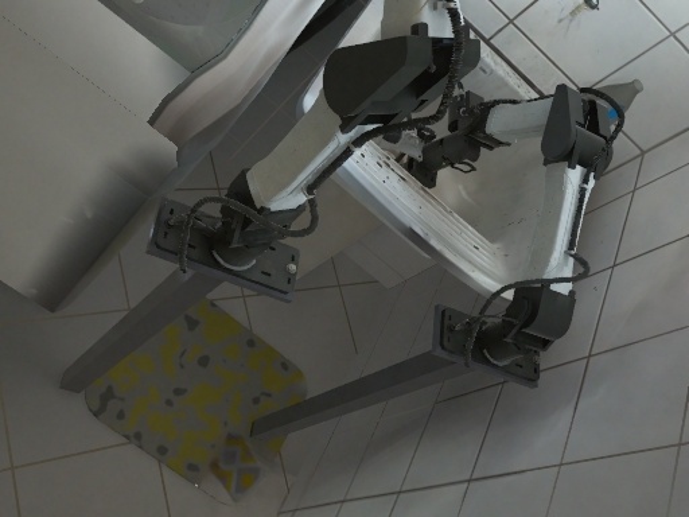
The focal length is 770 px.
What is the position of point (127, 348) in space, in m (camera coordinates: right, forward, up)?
(-0.387, 1.376, -0.159)

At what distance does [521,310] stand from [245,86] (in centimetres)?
50.5

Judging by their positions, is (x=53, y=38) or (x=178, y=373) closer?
(x=53, y=38)

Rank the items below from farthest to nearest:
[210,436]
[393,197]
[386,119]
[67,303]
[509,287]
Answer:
[210,436]
[67,303]
[393,197]
[509,287]
[386,119]

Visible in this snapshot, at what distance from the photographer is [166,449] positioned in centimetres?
175.4

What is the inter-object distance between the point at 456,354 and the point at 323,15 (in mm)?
763

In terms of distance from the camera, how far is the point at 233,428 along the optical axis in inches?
73.13

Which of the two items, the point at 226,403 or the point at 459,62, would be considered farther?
the point at 226,403

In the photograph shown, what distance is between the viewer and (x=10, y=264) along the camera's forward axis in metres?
1.585

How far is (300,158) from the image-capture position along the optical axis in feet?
2.723

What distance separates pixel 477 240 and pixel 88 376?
2.687ft

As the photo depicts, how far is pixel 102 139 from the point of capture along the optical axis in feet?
3.694

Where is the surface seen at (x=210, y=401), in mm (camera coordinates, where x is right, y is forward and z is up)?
(-321, 1850, -343)

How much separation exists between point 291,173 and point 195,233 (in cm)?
21.7

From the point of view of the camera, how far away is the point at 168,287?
115.9 centimetres

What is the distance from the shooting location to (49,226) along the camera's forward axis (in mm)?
1396

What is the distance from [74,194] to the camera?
1276 mm

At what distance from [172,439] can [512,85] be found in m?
1.075

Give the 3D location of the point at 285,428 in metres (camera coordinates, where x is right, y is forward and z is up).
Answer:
(-0.133, 1.749, -0.385)

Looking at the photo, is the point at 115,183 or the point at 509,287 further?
the point at 115,183

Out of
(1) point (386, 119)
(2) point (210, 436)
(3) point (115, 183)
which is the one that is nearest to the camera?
(1) point (386, 119)

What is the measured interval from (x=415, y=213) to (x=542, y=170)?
39.9 cm

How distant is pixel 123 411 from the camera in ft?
5.679
